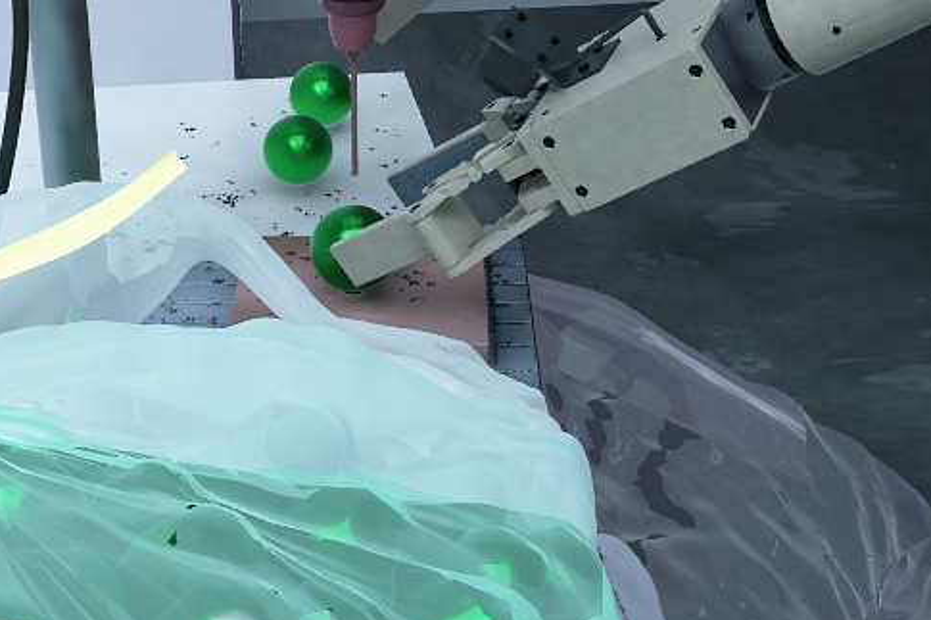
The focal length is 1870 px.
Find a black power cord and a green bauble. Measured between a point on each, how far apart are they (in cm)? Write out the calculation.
Black power cord: pixel (20, 25), depth ≈ 69.5 cm
Green bauble: pixel (294, 152), depth ≈ 99.7 cm
Gap across the image ≈ 9.7 cm
Depth gap = 99.7 - 69.5 = 30.2 cm
Straight-line distance = √(gap across the image² + depth gap²) = √(9.7² + 30.2²) = 31.7 cm
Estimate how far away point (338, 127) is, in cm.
110.0
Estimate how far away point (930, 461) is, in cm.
202.7
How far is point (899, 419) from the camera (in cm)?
210.8
